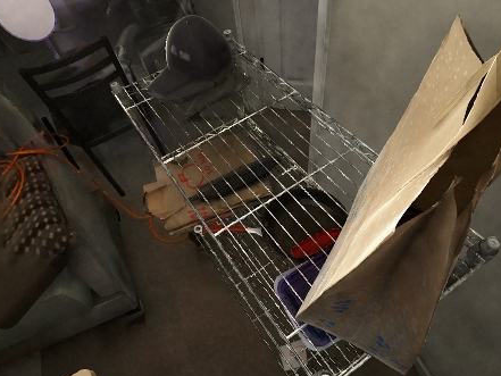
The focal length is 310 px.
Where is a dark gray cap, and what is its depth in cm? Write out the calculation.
Pixel: (193, 38)
Opposite edges: (181, 97), (211, 22)
Span in pixels = √((211 − 181)² + (97 − 22)²) = 81 px
Physical span ≈ 19.7 cm
Depth = focal length × physical span ÷ span in pixels = 310 × 19.7 ÷ 81 = 75.4 cm
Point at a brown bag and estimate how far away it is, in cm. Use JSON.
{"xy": [391, 275], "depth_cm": 36.3}
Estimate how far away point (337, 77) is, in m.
1.036
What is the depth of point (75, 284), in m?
1.265
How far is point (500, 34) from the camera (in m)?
0.525
